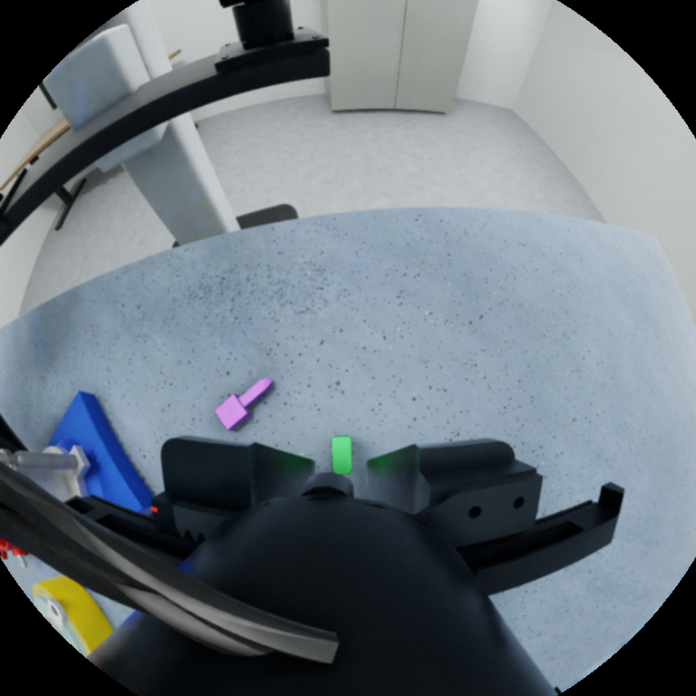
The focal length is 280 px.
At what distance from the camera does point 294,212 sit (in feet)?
2.899

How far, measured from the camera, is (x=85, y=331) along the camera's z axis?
0.667 ft

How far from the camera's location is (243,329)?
0.202 meters

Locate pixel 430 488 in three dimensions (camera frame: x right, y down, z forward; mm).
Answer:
(18, 31, 54)

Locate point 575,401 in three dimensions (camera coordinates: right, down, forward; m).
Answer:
(0.197, 0.047, 0.183)

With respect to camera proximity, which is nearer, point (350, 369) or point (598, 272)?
point (350, 369)

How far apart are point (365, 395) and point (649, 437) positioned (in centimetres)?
32.8

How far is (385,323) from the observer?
20.3cm

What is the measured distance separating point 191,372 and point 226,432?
5.5 cm

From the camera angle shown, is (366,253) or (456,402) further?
(366,253)

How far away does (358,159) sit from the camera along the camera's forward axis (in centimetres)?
129.7

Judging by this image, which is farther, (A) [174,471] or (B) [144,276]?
(B) [144,276]

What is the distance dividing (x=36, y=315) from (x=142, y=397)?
0.915 ft

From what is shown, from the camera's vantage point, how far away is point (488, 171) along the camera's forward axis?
1.307 m

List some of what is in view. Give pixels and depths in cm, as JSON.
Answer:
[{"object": "key", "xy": [229, 414], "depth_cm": 17.3}]

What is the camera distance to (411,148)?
1.348 metres

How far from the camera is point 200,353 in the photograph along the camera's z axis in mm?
196

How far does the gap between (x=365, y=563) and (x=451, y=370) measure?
0.184m
